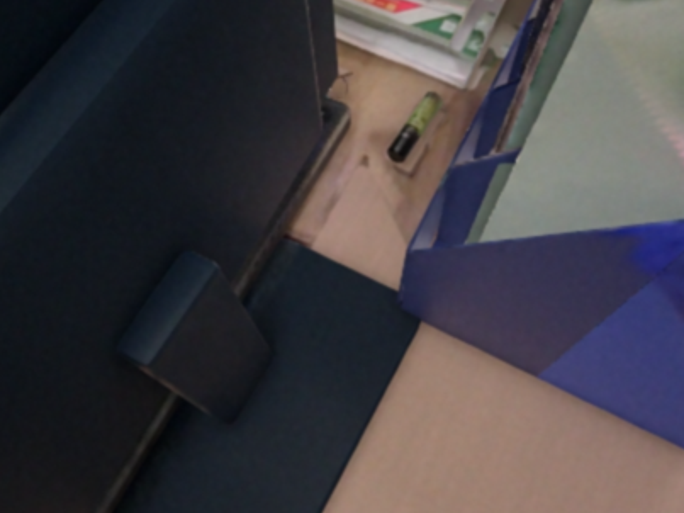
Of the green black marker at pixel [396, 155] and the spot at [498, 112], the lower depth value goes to the spot at [498, 112].
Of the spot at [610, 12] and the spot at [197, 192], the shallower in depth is the spot at [610, 12].
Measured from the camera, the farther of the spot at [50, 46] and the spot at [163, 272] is the spot at [163, 272].
